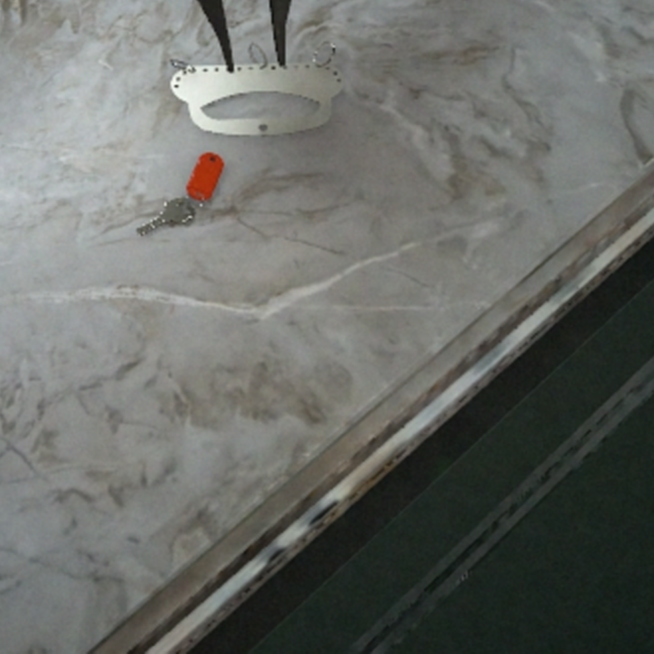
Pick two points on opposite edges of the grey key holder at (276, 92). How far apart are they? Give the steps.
Actual span ~ 13.9 cm
Endpoints: (188, 106), (344, 82)
Span in pixels = sqrt((344 - 188)**2 + (106 - 82)**2) = 158 px
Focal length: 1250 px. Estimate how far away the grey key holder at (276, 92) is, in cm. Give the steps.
Distance from the camera = focal length * actual span / span in pixels = 1250 * 13.9 / 158 = 110.0 cm
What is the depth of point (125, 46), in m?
1.114
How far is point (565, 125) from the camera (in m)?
1.071
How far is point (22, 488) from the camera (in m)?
0.860
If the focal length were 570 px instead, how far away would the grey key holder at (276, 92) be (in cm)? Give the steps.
Distance from the camera = focal length * actual span / span in pixels = 570 * 13.9 / 158 = 50.1 cm
